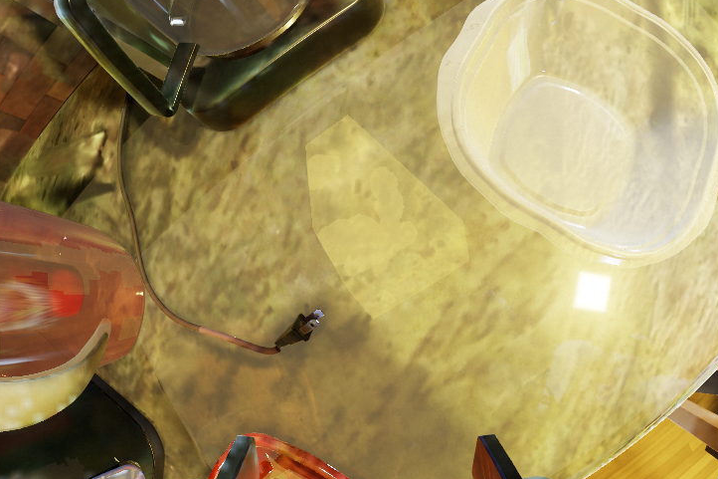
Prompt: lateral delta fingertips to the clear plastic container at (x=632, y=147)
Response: 0.203 m right

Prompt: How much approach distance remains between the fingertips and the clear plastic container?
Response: 0.100 m

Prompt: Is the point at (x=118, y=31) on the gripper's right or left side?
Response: left

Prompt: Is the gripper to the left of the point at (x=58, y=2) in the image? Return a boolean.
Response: false

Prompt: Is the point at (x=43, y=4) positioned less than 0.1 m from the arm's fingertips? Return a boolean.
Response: false

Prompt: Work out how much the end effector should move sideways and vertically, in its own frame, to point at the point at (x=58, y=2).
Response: 0.165 m left, then 0.209 m up

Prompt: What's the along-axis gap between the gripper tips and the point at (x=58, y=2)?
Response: 0.008 m

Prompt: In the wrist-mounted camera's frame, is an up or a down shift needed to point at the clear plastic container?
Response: up

